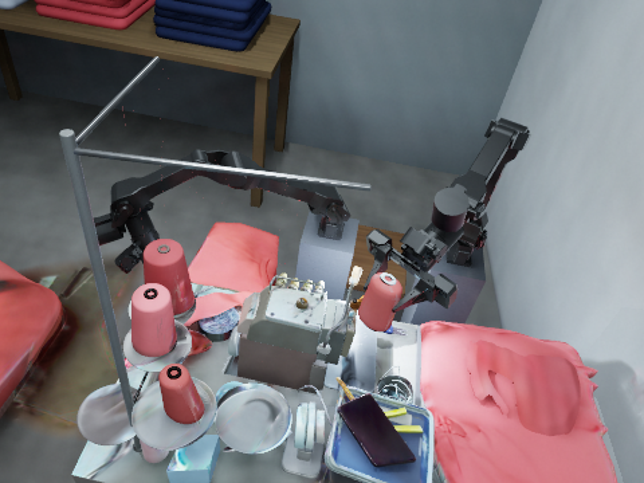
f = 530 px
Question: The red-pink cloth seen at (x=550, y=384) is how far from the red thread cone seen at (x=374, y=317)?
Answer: 54.8 centimetres

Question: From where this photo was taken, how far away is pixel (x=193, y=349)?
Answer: 119.7 centimetres

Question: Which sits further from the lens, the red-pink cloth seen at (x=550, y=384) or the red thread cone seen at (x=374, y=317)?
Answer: the red-pink cloth

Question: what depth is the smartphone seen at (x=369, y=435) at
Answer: 97.2 centimetres

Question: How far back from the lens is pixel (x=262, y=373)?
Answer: 119.9 centimetres

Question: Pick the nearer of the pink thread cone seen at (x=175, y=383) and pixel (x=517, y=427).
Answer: the pink thread cone seen at (x=175, y=383)

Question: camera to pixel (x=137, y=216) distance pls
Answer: 117.5 centimetres

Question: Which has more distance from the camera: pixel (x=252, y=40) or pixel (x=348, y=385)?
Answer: pixel (x=252, y=40)

